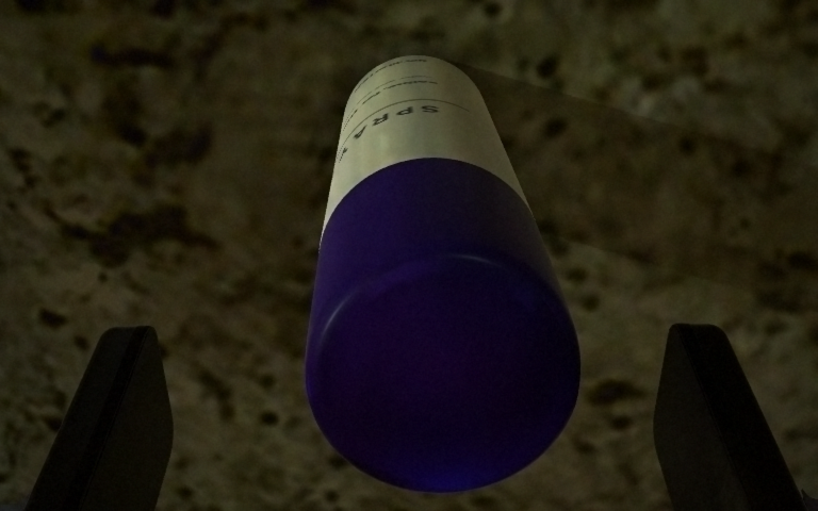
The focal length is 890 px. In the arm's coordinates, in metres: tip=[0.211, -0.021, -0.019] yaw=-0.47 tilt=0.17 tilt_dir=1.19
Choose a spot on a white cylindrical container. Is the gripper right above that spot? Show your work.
White cylindrical container: pixel (423, 126)
Spot straight below the gripper: (414, 297)
Gap right in the image ≈ 0.002 m
Gap up in the image ≈ 0.023 m
Image right, in the arm's axes = (cos(yaw), sin(yaw)) = (cos(-0.47), sin(-0.47)) = (0.892, -0.453)
Image up, in the arm's axes = (-sin(yaw), cos(yaw)) = (0.453, 0.892)
Move = gap right · image right + gap up · image up = 0.002 · (0.892, -0.453) + 0.023 · (0.453, 0.892) = (0.012, 0.020) m
Target = tip + move = (0.211, -0.021) + (0.012, 0.020) = (0.223, -0.001) m
Distance to move = √(0.012² + 0.020²) = 0.023 m
Lined up (within 0.02 m)? 0.023 ≥ 0.02, so no
